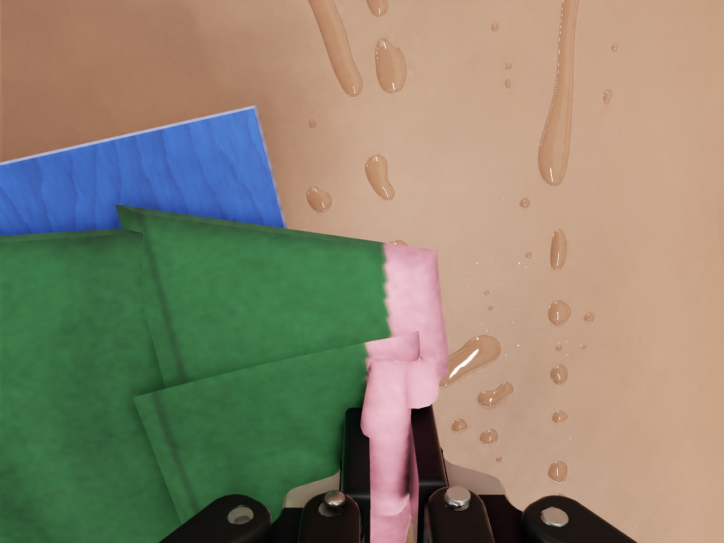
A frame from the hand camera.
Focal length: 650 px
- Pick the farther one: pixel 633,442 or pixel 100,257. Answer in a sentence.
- Of pixel 633,442 and pixel 100,257, the one farther from the camera is pixel 633,442.
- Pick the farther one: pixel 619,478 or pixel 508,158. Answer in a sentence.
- Of pixel 619,478 and pixel 508,158, the one farther from the camera is pixel 619,478.
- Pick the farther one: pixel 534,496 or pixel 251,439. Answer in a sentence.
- Of pixel 534,496 and pixel 251,439, the one farther from the camera is pixel 534,496.
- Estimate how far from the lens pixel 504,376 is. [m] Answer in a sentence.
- Looking through the camera, pixel 504,376 is about 0.313 meters away.
